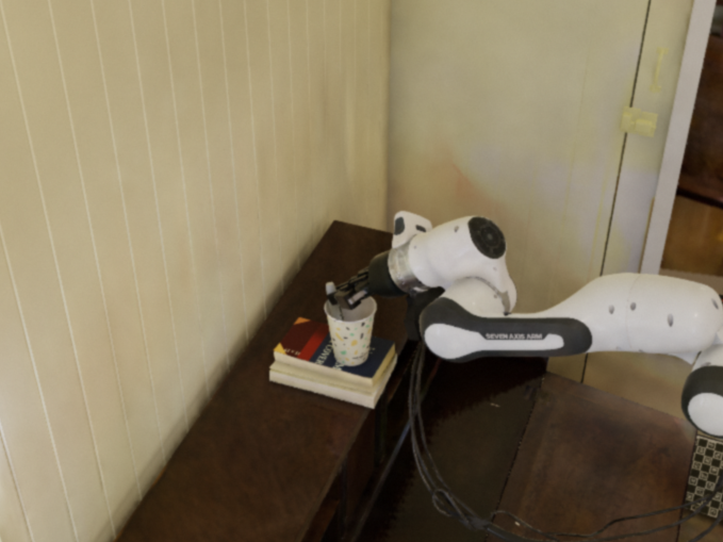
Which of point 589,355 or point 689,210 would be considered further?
point 589,355

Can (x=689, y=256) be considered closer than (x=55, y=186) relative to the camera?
No

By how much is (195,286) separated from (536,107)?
1050 millimetres

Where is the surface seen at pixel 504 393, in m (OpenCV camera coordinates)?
(0.301, 0.259, 2.298)

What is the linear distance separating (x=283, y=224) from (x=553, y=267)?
88.5 centimetres

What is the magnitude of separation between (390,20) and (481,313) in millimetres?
1138

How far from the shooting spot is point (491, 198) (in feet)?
8.871

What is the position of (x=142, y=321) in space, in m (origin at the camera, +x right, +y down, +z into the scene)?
(-0.337, 0.077, 1.664)

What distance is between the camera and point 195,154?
1.712m

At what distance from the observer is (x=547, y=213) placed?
2.668m

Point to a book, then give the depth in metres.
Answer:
[310,339], 1.965 metres

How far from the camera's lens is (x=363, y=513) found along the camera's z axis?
6.669 ft

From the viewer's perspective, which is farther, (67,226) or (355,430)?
(355,430)

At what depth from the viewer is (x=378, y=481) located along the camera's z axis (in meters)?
2.095

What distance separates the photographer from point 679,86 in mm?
2325

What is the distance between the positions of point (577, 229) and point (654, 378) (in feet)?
1.581

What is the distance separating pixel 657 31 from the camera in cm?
230.3

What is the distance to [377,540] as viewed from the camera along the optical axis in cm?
198.7
